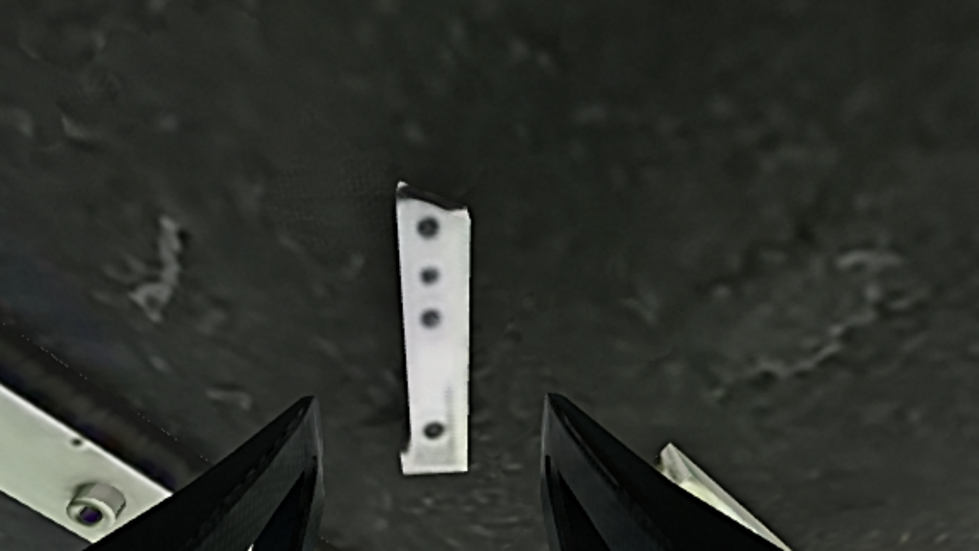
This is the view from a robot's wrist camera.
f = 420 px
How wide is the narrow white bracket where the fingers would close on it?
about 1.7cm
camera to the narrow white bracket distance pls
about 10.7cm
